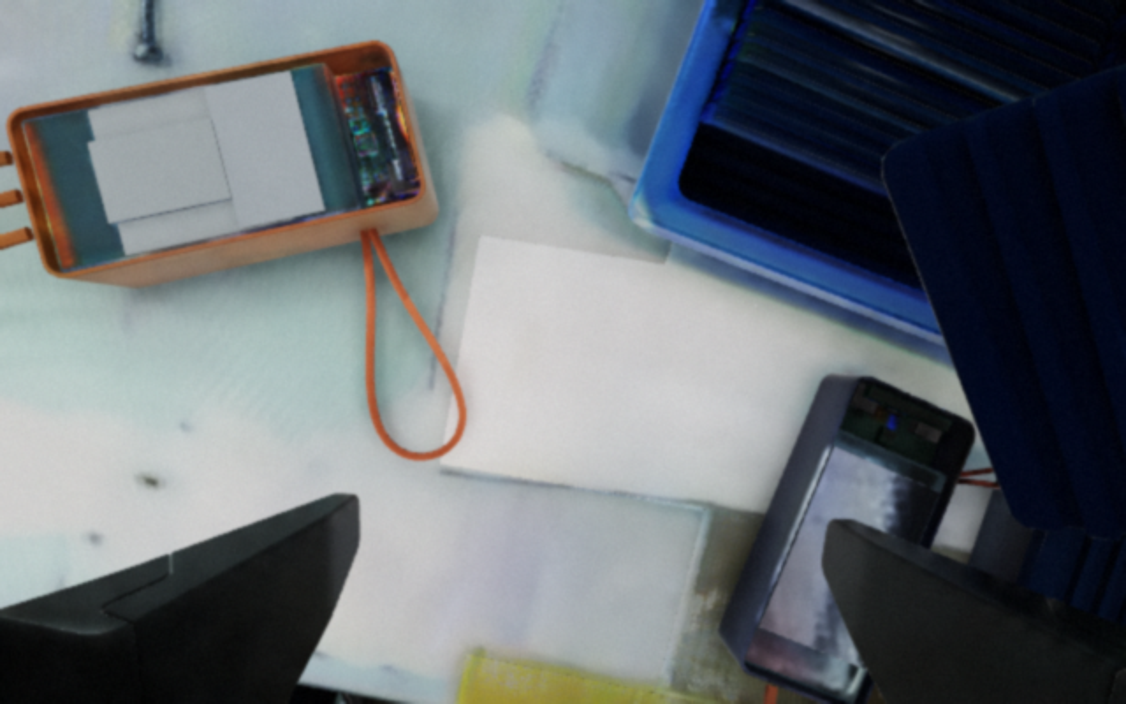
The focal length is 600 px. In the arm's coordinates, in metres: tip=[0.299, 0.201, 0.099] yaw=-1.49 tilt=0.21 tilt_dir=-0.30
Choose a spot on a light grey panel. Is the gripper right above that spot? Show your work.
Light grey panel: pixel (259, 166)
Spot straight below the gripper: (539, 414)
Error right in the image ≈ -0.118 m
Error up in the image ≈ 0.099 m
Image right, in the arm's axes = (cos(yaw), sin(yaw)) = (cos(-1.49), sin(-1.49)) = (0.081, -0.997)
Image up, in the arm's axes = (-sin(yaw), cos(yaw)) = (0.997, 0.081)
Move = error right × image right + error up × image up = -0.118 × (0.081, -0.997) + 0.099 × (0.997, 0.081) = (0.089, 0.126) m
Goal = tip + move = (0.299, 0.201) + (0.089, 0.126) = (0.388, 0.327) m
Distance to move = √(0.089² + 0.126²) = 0.154 m
Lined up (within 0.02 m)? 0.154 ≥ 0.02, so no
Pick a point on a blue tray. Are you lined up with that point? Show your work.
Blue tray: pixel (692, 219)
Spot straight below the gripper: (539, 414)
Error right in the image ≈ 0.052 m
Error up in the image ≈ 0.087 m
Image right, in the arm's axes = (cos(yaw), sin(yaw)) = (cos(-1.49), sin(-1.49)) = (0.081, -0.997)
Image up, in the arm's axes = (-sin(yaw), cos(yaw)) = (0.997, 0.081)
Move = error right × image right + error up × image up = 0.052 × (0.081, -0.997) + 0.087 × (0.997, 0.081) = (0.091, -0.045) m
Goal = tip + move = (0.299, 0.201) + (0.091, -0.045) = (0.390, 0.156) m
Distance to move = √(0.091² + (-0.045)²) = 0.102 m
Lined up (within 0.02 m)? 0.102 ≥ 0.02, so no
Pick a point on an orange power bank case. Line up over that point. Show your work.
Orange power bank case: pixel (347, 155)
Spot straight below the gripper: (539, 414)
Error right in the image ≈ -0.086 m
Error up in the image ≈ 0.107 m
Image right, in the arm's axes = (cos(yaw), sin(yaw)) = (cos(-1.49), sin(-1.49)) = (0.081, -0.997)
Image up, in the arm's axes = (-sin(yaw), cos(yaw)) = (0.997, 0.081)
Move = error right × image right + error up × image up = -0.086 × (0.081, -0.997) + 0.107 × (0.997, 0.081) = (0.100, 0.094) m
Goal = tip + move = (0.299, 0.201) + (0.100, 0.094) = (0.399, 0.295) m
Distance to move = √(0.100² + 0.094²) = 0.137 m
Lined up already (within 0.02 m)? 0.137 ≥ 0.02, so no
